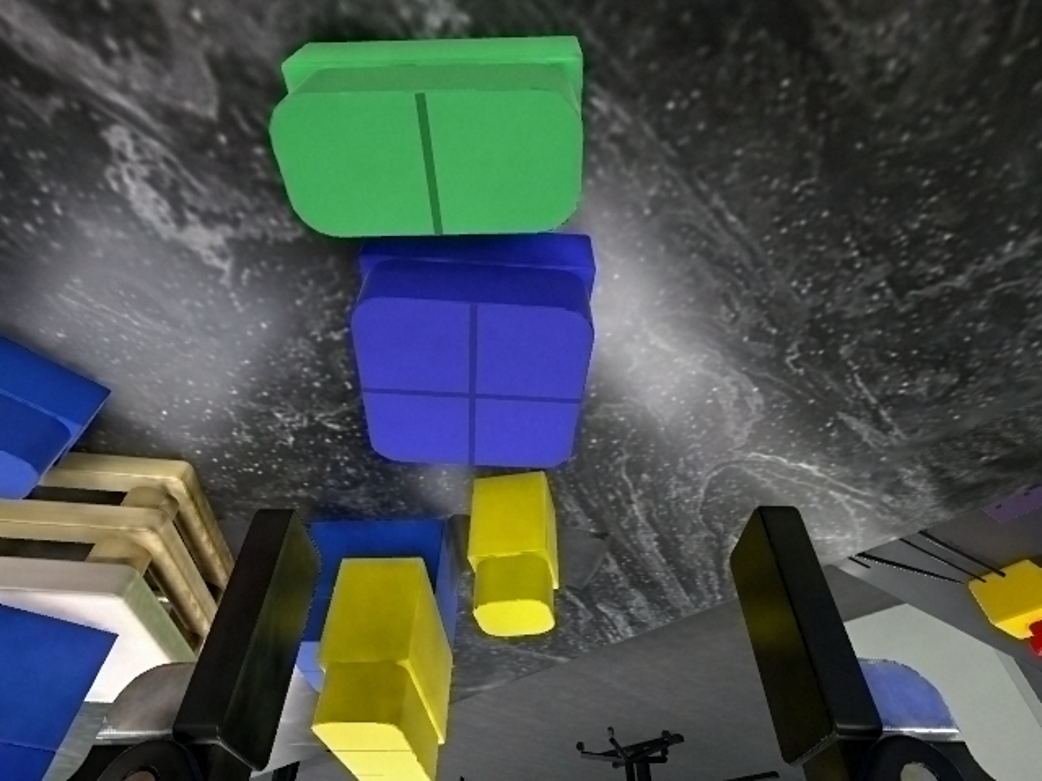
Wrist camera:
Does a 10 centimetres opening suffice to grasp the green toy brick at (x=425, y=122) across its width? Write 1 for yes and 0 for no.

1

How wide is the small yellow toy brick at (x=528, y=549), so I know how far to open the claw? A rough figure will do.

~4 centimetres

Of the green toy brick at (x=425, y=122) and the yellow toy brick at (x=407, y=685), which lies nearer to the camera?

The green toy brick

